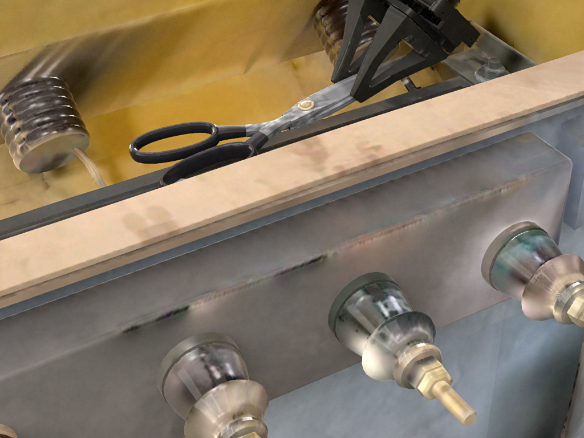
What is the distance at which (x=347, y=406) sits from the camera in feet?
3.062

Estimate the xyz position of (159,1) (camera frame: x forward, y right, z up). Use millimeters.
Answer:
(1068, -111, 183)

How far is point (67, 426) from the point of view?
0.720 metres

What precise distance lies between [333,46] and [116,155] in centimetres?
22.9

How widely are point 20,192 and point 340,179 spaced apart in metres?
0.462

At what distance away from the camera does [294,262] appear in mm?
754

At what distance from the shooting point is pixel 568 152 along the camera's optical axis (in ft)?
2.908

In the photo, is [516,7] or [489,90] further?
[516,7]

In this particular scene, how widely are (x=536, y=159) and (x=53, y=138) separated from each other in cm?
41.7

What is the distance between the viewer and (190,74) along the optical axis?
3.935ft

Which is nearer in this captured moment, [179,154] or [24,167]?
[179,154]

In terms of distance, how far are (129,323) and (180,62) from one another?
0.502m

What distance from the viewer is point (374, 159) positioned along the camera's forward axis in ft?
2.517

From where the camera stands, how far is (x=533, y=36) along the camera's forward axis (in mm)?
1168

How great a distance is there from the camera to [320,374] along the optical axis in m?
0.818

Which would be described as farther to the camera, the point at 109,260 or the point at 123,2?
the point at 123,2

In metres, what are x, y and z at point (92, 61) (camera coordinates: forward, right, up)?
(1.091, -0.172, 0.136)
